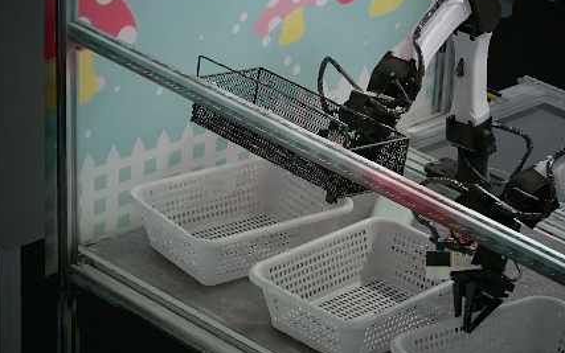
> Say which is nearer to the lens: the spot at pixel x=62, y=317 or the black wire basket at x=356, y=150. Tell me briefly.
Closer: the black wire basket at x=356, y=150
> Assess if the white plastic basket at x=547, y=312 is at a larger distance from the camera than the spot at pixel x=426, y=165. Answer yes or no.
No
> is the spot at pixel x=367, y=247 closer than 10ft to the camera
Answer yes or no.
No
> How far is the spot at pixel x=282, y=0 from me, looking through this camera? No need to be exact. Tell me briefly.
Depth: 14ft.
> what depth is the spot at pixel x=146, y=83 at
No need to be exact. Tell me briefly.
Around 13ft.
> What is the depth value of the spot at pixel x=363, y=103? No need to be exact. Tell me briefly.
I'd say 13ft.
